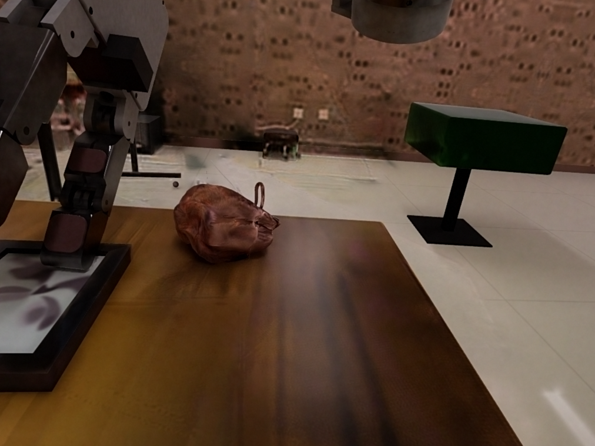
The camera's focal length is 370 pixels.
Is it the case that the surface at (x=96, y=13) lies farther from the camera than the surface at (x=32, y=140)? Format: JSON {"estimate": true}
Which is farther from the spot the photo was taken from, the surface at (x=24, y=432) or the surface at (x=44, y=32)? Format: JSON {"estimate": "surface at (x=44, y=32)"}
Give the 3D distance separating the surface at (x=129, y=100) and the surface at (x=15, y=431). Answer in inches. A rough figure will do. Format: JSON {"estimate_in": 11}
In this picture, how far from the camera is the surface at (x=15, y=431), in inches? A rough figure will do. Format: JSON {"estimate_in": 8}
